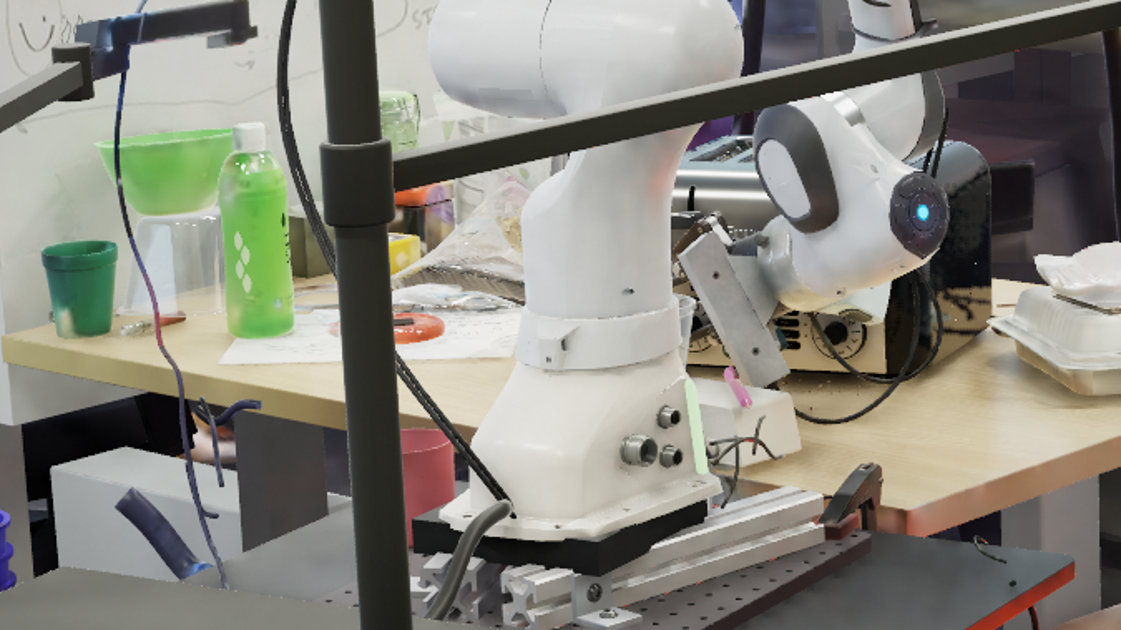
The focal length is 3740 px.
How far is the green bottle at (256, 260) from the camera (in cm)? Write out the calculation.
Real span ≈ 21.2 cm
Edges: (248, 123), (261, 338)
Span in the image = √((261 − 248)² + (338 − 123)²) = 215 px
Distance from the camera = focal length × real span ÷ span in the image = 3740 × 21.2 ÷ 215 = 368.8 cm
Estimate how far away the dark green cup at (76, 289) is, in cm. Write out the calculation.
Real span ≈ 6.4 cm
Edges: (50, 292), (114, 286)
Span in the image = √((114 − 50)² + (292 − 286)²) = 64 px
Distance from the camera = focal length × real span ÷ span in the image = 3740 × 6.4 ÷ 64 = 374.0 cm
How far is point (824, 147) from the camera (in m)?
3.11
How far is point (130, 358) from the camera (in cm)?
363.6
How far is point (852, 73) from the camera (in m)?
2.55
